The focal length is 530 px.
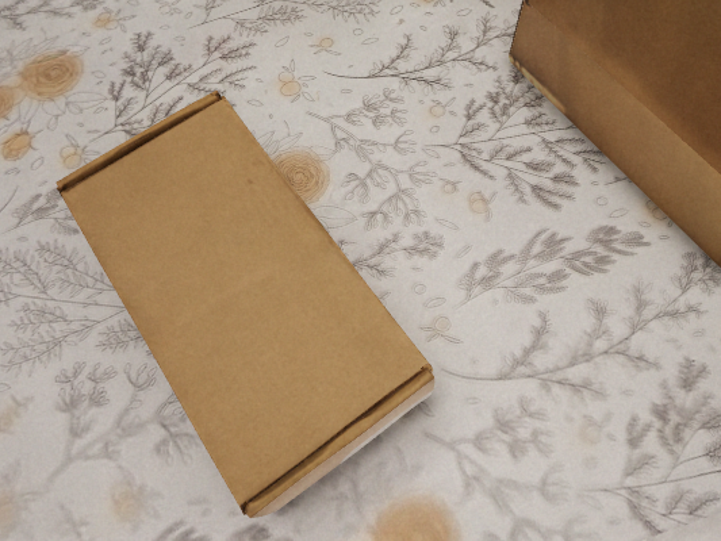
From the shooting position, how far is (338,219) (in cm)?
30.3

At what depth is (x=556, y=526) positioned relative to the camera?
238mm

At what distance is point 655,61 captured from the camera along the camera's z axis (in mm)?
244

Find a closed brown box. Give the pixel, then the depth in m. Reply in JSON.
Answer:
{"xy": [315, 359], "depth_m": 0.222}

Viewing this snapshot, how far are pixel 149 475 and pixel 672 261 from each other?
291mm

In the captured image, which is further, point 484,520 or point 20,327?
point 20,327

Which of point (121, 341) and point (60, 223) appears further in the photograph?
point (60, 223)

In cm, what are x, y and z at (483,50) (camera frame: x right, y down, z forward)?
(8.0, -14.3, 34.0)

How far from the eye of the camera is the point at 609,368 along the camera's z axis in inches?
10.31

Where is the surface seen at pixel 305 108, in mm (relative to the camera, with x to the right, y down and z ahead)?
(-34, -101, 332)

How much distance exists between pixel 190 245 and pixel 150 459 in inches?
4.23

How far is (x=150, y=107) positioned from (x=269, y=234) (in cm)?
15.7

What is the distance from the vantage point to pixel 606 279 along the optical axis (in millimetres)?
279

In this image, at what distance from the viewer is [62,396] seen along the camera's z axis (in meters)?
0.28

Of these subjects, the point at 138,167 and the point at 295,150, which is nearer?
the point at 138,167

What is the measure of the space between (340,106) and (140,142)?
0.400 feet

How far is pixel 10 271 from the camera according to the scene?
30.4 cm

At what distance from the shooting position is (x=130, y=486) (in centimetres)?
25.8
